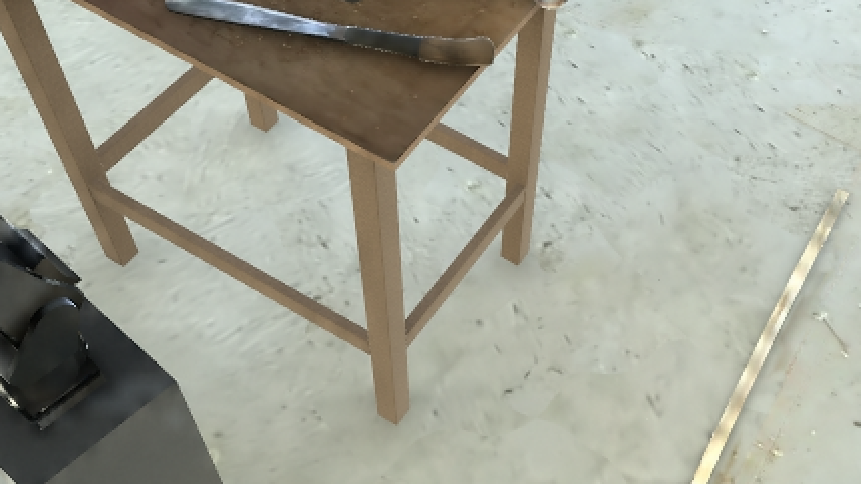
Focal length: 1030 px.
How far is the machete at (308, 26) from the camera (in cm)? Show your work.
Real span ≈ 35.5 cm
Edge pixels: (166, 6), (493, 54)
Span in the image = sqrt((493 - 166)^2 + (54 - 6)^2) = 331 px
Distance = focal length * real span / span in the image = 1030 * 35.5 / 331 = 110.5 cm
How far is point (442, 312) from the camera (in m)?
1.858
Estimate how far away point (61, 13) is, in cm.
215.7
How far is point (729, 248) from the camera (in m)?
2.016
